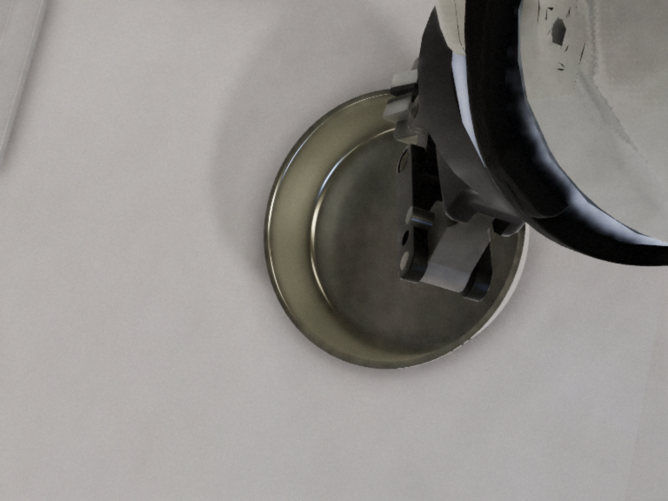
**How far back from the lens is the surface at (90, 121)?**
Close to 25.4in.

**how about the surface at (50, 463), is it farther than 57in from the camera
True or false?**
False.

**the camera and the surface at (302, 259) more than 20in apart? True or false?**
True.

